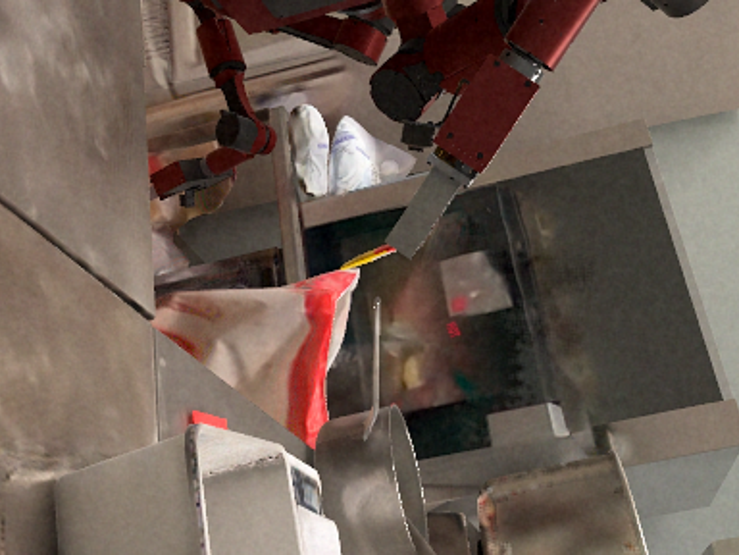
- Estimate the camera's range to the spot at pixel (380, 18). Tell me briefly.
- Approximately 1.51 meters.
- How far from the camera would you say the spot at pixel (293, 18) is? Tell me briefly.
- Approximately 1.31 meters.
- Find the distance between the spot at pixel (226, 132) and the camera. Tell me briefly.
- Roughly 1.64 meters from the viewpoint.
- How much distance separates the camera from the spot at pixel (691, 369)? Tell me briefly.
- Around 1.68 meters.
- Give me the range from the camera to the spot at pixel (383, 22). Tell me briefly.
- Roughly 1.53 meters.
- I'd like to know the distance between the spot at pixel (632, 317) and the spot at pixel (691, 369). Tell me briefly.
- Approximately 0.14 meters.
